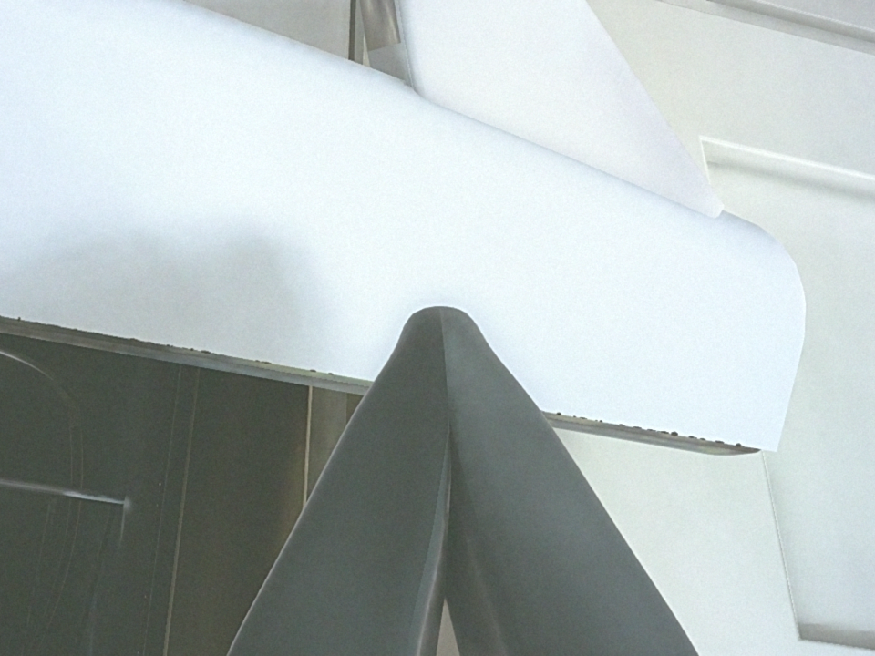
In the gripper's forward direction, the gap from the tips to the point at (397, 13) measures 51 mm.
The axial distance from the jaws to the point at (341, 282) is 28 mm.
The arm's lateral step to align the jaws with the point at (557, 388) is 18 mm right.
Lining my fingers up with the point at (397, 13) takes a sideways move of 4 mm left.
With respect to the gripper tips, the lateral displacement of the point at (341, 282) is 12 mm left.
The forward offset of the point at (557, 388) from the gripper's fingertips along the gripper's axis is 25 mm.
